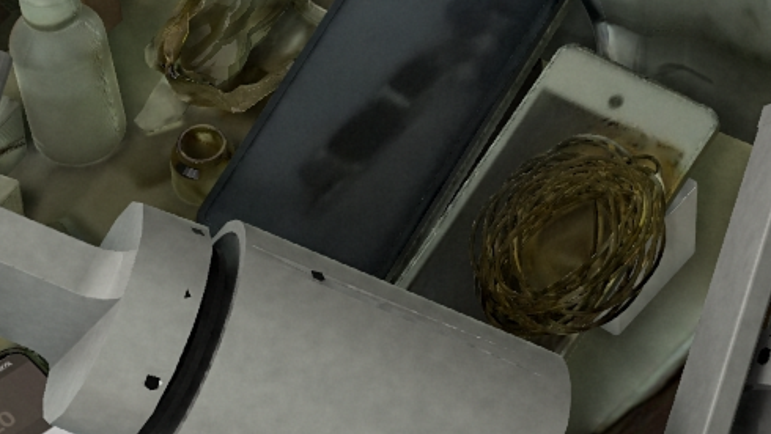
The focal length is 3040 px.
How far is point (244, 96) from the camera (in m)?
1.213
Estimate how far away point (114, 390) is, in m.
0.750
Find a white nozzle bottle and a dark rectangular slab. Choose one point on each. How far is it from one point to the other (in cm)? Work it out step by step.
White nozzle bottle: at (87, 132), depth ≈ 119.7 cm
Dark rectangular slab: at (413, 33), depth ≈ 116.9 cm
Gap across the image ≈ 13.4 cm
Depth gap = 119.7 - 116.9 = 2.8 cm
Distance = √(gap across the image² + depth gap²) = √(13.4² + 2.8²) = 13.7 cm
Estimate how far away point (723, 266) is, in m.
0.845
